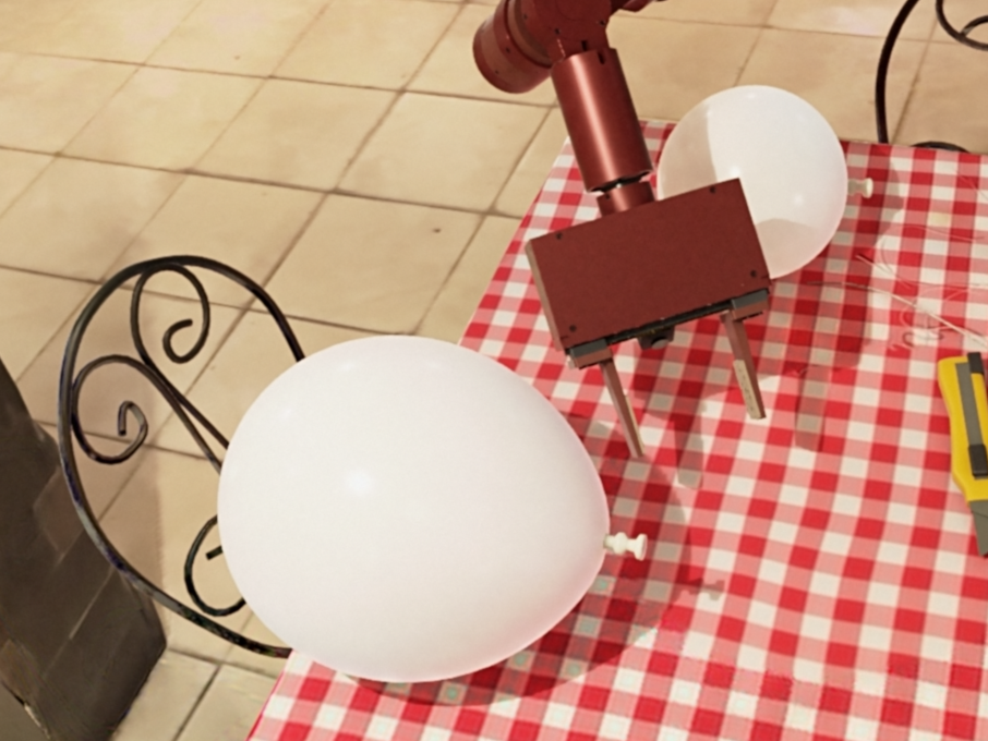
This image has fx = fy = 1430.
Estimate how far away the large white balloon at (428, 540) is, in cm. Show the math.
True size ≈ 21.3 cm
Edge pixels: (295, 364), (513, 653)
Apparent size = √((513 - 295)² + (653 - 364)²) = 362 px
Depth = focal length × true size / apparent size = 1430 × 21.3 / 362 = 84.1 cm
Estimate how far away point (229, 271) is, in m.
1.320
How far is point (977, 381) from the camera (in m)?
0.997
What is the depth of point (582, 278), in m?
0.907
